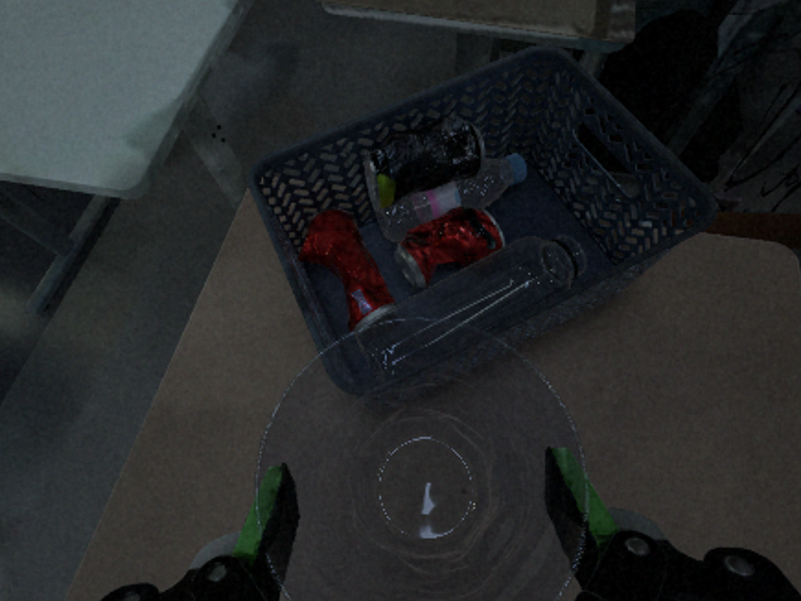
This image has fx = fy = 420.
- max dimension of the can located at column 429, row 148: 4.4 in
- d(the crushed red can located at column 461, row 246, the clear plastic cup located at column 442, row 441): 8.9 in
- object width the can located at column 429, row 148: 2.2 in
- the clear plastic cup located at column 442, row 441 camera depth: 9.1 in
